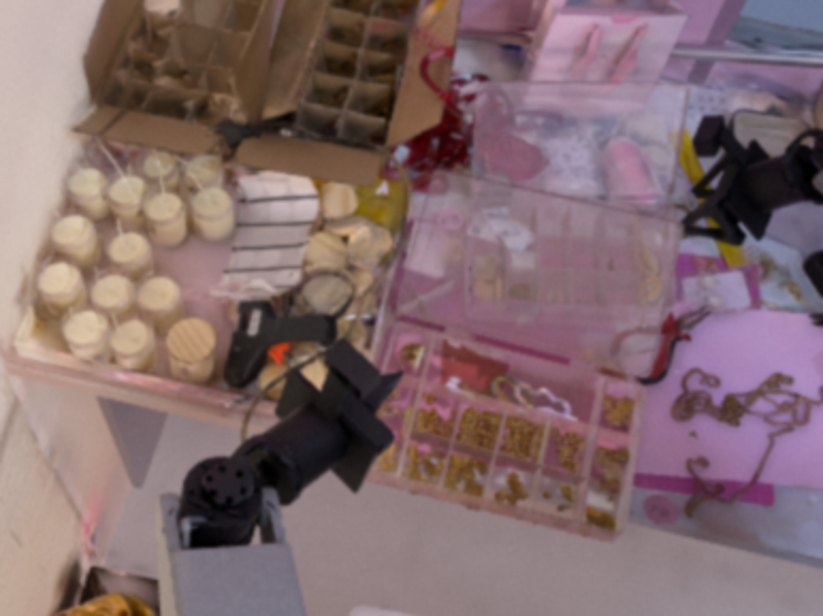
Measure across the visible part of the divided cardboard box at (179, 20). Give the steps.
Real size ≈ 20.4 cm
Opposite edges: (102, 6), (272, 38)
Size in pixels = sqrt((272 - 102)^2 + (38 - 6)^2) = 173 px
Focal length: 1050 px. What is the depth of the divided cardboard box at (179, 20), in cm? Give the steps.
Depth = focal length * real size / size in pixels = 1050 * 20.4 / 173 = 123.8 cm
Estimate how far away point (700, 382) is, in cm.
120.1
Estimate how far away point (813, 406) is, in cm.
119.6
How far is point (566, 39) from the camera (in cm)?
124.6
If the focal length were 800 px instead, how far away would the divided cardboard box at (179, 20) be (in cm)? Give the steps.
Depth = focal length * real size / size in pixels = 800 * 20.4 / 173 = 94.3 cm
